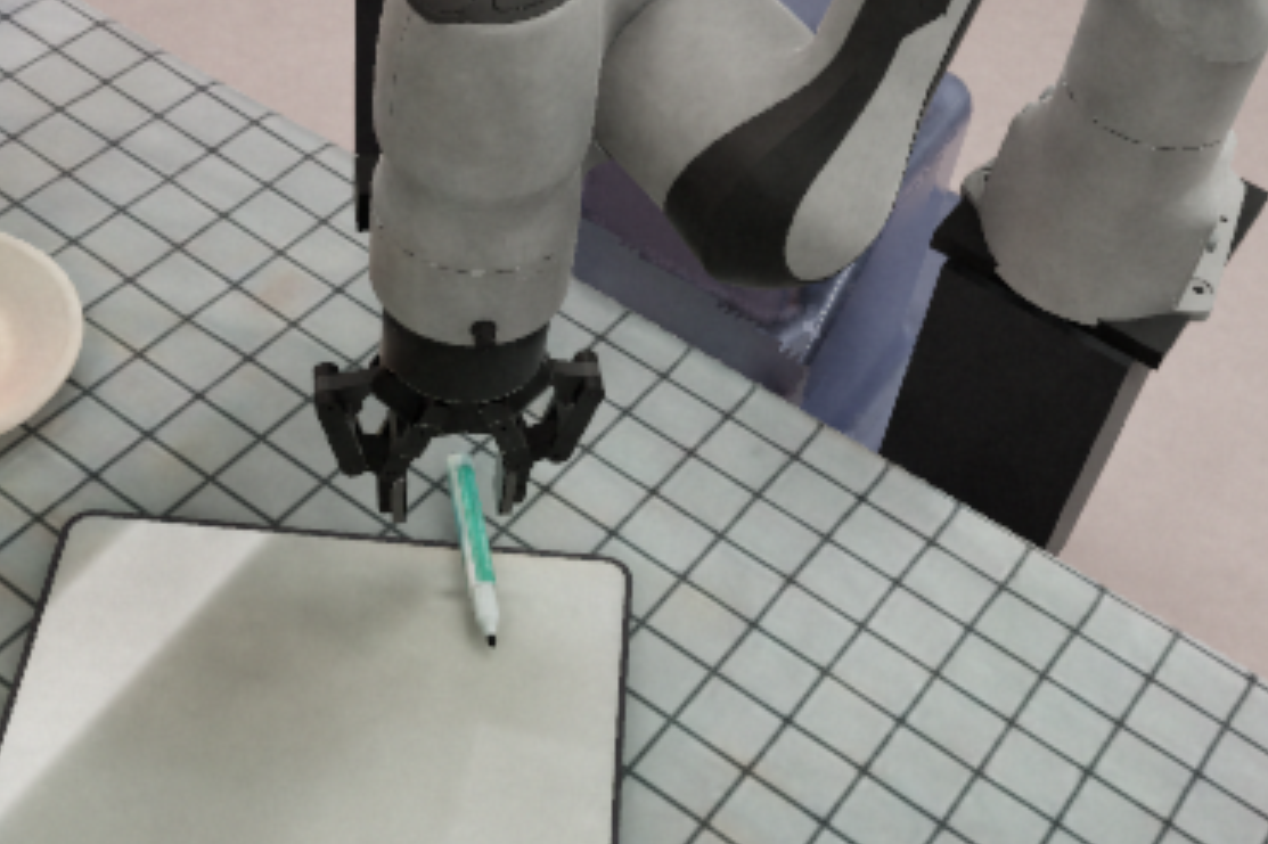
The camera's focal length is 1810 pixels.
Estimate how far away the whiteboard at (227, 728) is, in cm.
86.6
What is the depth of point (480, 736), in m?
0.897
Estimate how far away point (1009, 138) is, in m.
1.181
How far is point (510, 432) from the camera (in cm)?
86.3
